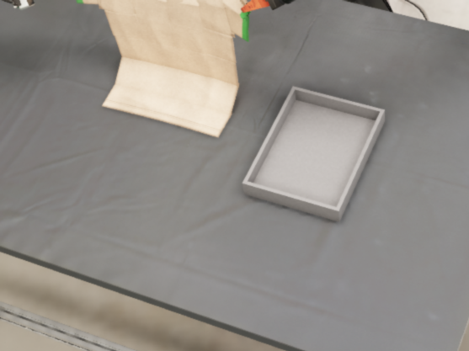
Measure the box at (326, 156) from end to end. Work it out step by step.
Actual size: about 22.0 cm
Edges: (269, 131), (361, 172)
Size in pixels = sqrt((361 - 269)^2 + (172 - 131)^2) = 101 px
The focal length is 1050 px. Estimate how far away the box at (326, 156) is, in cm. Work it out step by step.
Distance from the camera = focal length * actual size / size in pixels = 1050 * 22.0 / 101 = 228.7 cm
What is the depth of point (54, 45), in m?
2.51
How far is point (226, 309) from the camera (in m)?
2.05
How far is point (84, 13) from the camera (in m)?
2.56
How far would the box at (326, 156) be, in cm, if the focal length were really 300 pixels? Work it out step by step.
Distance from the camera = focal length * actual size / size in pixels = 300 * 22.0 / 101 = 65.3 cm
